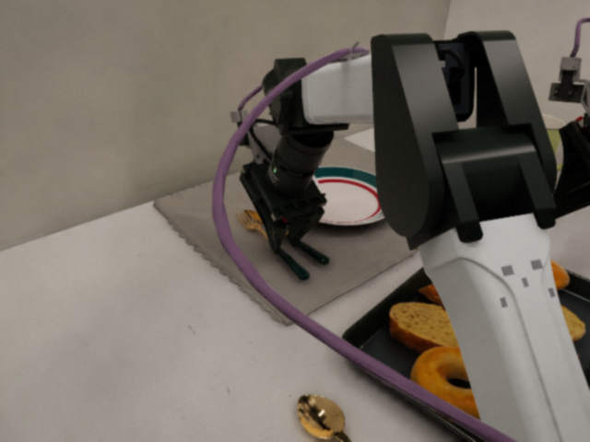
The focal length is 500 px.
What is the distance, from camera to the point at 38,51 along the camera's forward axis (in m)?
0.68

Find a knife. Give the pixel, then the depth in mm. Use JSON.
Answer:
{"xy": [325, 261], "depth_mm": 715}

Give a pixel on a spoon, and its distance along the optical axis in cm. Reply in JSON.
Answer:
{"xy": [319, 420], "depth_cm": 51.2}

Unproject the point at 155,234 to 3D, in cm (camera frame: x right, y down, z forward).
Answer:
(-22.0, 2.1, 79.0)

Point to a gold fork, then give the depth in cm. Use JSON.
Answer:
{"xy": [294, 269], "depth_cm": 69.7}

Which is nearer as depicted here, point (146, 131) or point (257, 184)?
point (257, 184)

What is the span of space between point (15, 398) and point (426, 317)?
465 millimetres

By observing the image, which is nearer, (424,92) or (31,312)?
(424,92)

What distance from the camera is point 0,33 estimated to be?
640 mm

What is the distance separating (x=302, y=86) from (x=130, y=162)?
447mm

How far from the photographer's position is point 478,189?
290mm

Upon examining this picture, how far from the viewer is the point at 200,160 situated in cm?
92.3

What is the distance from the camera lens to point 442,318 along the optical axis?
1.996 feet

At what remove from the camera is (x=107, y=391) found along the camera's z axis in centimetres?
53.7

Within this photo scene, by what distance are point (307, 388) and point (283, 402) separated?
0.106 feet

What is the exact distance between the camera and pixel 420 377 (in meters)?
0.52

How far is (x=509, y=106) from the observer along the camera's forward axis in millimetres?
305

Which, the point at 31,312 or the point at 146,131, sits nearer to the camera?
the point at 31,312

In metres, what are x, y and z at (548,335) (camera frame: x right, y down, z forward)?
(0.137, 0.062, 0.272)

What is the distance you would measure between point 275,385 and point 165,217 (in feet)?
1.26
